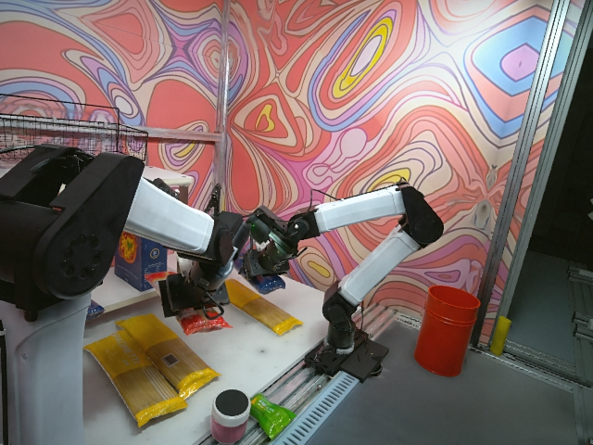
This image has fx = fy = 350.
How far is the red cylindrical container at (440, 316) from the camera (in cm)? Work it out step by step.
Actual size ~ 20.5 cm
Edge pixels: (435, 374), (456, 288)
Apparent size = sqrt((456 - 435)**2 + (374 - 288)**2) = 89 px
Depth = focal length * actual size / apparent size = 350 * 20.5 / 89 = 80.6 cm
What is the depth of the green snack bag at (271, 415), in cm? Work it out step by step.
Actual size ~ 7.8 cm
Edge pixels: (253, 396), (283, 427)
Apparent size = sqrt((283 - 253)**2 + (427 - 396)**2) = 43 px
Depth = focal length * actual size / apparent size = 350 * 7.8 / 43 = 63.5 cm
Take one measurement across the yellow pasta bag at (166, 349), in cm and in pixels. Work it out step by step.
Actual size ~ 7.9 cm
Edge pixels: (152, 362), (179, 338)
Apparent size = sqrt((179 - 152)**2 + (362 - 338)**2) = 36 px
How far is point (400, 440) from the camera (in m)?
0.60
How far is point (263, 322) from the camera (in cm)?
88.8
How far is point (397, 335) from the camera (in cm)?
93.1
